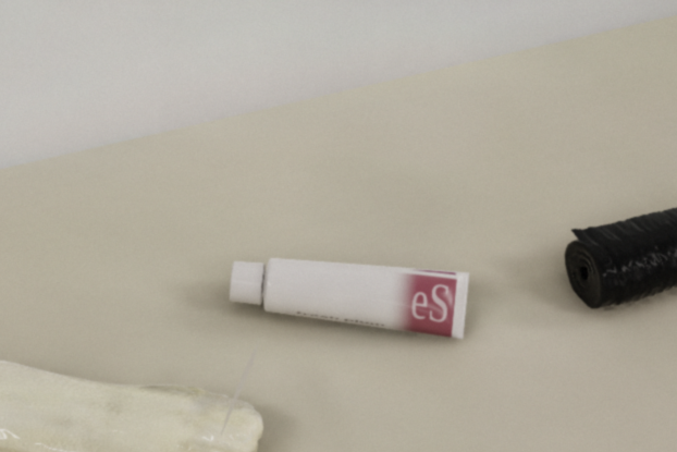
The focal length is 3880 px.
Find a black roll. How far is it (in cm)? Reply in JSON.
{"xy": [623, 253], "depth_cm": 241.2}
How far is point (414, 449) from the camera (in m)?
2.326
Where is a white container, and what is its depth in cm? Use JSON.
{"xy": [435, 307], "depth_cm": 239.6}
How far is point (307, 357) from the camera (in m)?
2.391
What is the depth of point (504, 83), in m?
2.612
